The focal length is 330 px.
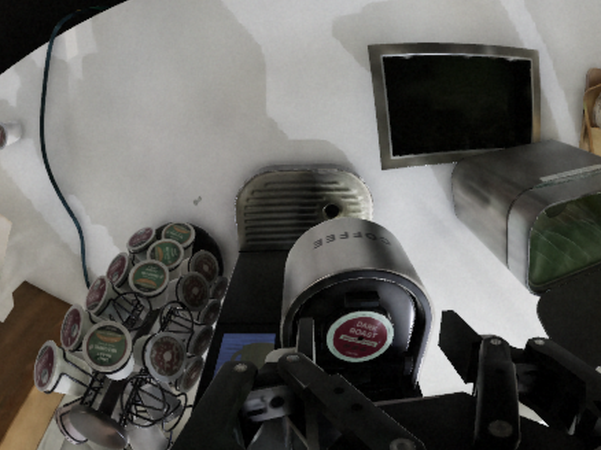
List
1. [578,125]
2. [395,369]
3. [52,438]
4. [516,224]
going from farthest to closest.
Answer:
[52,438], [578,125], [516,224], [395,369]

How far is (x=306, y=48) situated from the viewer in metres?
0.419

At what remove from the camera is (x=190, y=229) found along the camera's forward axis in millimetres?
473

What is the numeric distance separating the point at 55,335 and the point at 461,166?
781 millimetres

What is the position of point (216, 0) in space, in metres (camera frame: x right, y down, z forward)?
(-0.122, -0.318, 0.389)

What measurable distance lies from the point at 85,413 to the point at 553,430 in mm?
330

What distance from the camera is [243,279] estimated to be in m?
0.428

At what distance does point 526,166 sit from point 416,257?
24.3 cm

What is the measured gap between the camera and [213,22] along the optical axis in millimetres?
402

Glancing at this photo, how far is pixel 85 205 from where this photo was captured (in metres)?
0.505

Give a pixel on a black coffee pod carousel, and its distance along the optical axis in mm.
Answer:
(96, 420), 223 mm

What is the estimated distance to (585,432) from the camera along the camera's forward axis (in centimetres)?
5.8

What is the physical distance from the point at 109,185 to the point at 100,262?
6.12 inches

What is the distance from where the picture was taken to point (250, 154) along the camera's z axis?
0.479 m

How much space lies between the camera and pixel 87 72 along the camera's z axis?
0.419 metres

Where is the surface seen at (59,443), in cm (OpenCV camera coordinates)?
(-64.5, 53.4, 57.0)

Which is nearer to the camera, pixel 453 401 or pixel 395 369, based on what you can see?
pixel 453 401

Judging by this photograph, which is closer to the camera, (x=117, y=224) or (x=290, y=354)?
(x=290, y=354)
